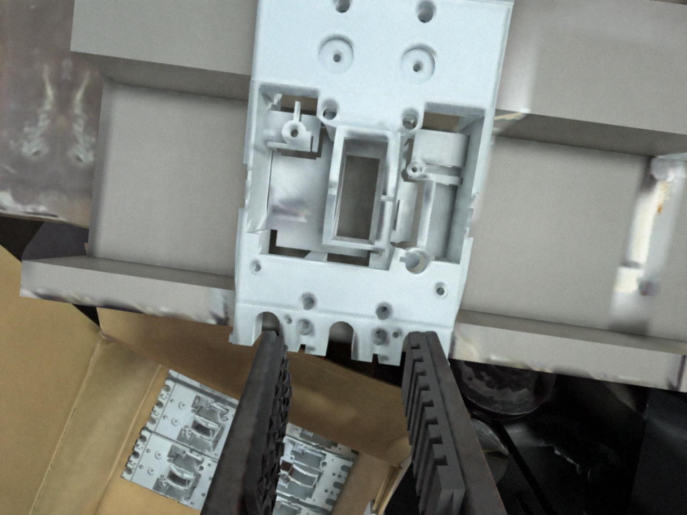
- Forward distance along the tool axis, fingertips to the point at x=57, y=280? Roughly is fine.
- Close to 2 inches.
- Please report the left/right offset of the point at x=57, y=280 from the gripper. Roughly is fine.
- It's 5 inches left.
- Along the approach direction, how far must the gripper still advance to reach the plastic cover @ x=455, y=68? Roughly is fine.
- Approx. 2 inches.
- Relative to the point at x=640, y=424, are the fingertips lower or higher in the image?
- The fingertips are higher in the image.
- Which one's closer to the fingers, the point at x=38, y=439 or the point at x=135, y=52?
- The point at x=135, y=52 is closer.
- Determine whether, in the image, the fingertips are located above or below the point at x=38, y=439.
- The fingertips appear above the point at x=38, y=439 in the image.
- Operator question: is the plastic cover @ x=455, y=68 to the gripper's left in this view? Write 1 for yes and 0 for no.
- 0
